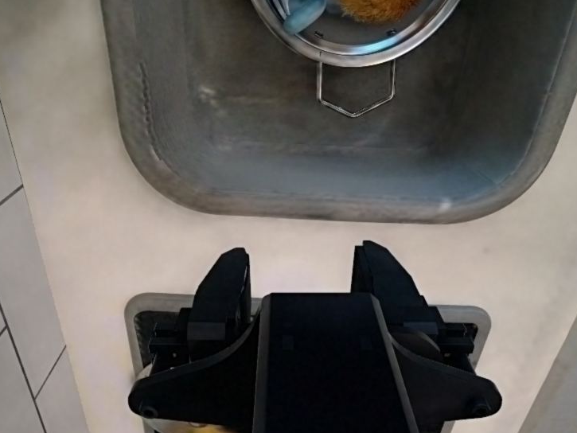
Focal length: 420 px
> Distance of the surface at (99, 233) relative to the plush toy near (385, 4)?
Around 16.2cm, point to point.
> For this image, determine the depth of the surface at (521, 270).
It's about 21.4cm away.
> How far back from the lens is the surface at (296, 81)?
23.3cm from the camera.
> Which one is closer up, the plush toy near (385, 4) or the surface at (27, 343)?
Pretty sure it's the plush toy near (385, 4).
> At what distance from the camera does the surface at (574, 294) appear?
About 22.2cm.
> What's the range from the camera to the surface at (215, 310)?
Estimated at 12.9cm.
